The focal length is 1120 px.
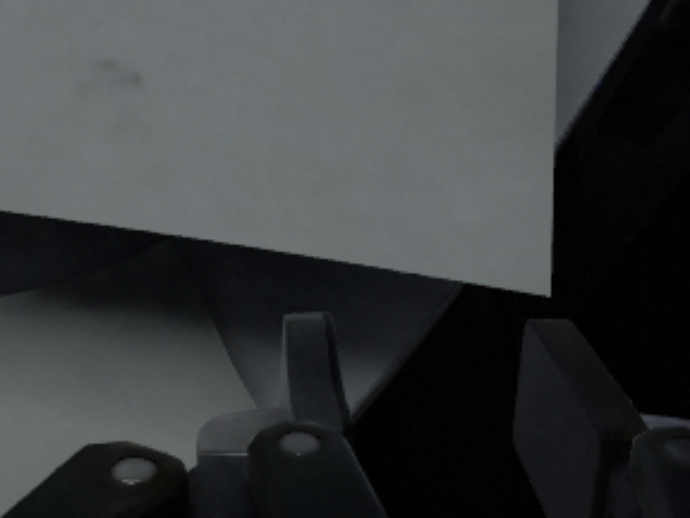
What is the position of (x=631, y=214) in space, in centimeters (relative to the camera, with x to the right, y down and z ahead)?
(28.2, -4.5, 112.9)

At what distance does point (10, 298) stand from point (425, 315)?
9.3cm

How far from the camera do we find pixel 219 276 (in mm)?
256

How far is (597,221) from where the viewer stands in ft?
3.678

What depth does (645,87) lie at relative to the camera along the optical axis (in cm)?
33.9

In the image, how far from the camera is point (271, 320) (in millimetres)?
253

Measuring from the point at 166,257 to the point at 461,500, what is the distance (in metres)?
0.769

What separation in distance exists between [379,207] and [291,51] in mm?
39

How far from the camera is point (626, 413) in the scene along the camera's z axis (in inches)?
5.67

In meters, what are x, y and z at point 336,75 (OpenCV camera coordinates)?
(-0.002, -0.037, 0.222)

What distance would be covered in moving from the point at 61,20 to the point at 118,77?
19mm

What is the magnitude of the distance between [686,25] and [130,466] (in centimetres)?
24.3

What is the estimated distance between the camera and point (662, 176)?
115.4 centimetres

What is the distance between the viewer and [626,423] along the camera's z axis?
0.463 feet

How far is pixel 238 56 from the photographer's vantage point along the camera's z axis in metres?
0.221

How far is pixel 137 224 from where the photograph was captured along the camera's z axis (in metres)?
0.201

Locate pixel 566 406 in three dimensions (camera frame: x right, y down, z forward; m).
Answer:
(0.029, 0.020, 0.152)
